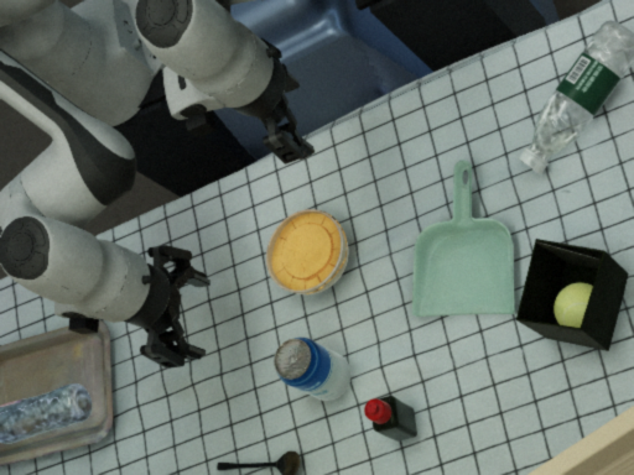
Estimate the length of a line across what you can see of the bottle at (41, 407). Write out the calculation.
Physical span ≈ 5.1 cm
Endpoints: (38, 395), (48, 430)
Apparent span = sqrt((48 - 38)^2 + (430 - 395)^2) = 36 px
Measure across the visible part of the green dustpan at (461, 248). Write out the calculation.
Physical span ≈ 20.3 cm
Endpoints: (460, 160), (463, 315)
Apparent span = sqrt((463 - 460)^2 + (315 - 160)^2) = 155 px
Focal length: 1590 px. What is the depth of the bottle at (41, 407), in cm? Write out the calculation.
Depth = focal length * physical span / apparent span = 1590 * 5.1 / 36 = 225.2 cm
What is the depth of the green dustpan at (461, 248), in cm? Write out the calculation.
Depth = focal length * physical span / apparent span = 1590 * 20.3 / 155 = 208.2 cm
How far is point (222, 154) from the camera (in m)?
2.57
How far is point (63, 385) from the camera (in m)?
2.32
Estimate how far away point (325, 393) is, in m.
2.07
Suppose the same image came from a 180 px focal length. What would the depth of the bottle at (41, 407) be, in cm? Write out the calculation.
Depth = focal length * physical span / apparent span = 180 * 5.1 / 36 = 25.5 cm
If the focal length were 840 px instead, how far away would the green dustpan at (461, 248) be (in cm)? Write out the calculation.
Depth = focal length * physical span / apparent span = 840 * 20.3 / 155 = 110.0 cm
